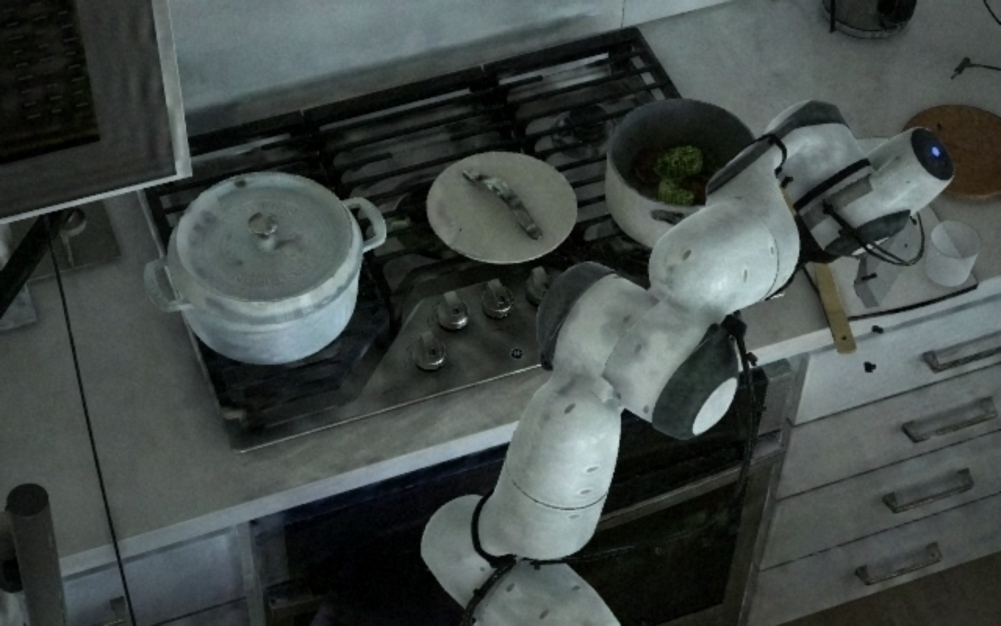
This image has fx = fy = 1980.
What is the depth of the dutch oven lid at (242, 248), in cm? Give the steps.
True span ≈ 24.0 cm
Edge pixels: (167, 248), (362, 248)
Span in the image = 362 - 167 = 195 px
Depth = focal length × true span / span in the image = 1980 × 24.0 / 195 = 243.7 cm
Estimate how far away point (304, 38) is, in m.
2.75
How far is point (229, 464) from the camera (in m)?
2.45
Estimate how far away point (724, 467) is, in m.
2.75
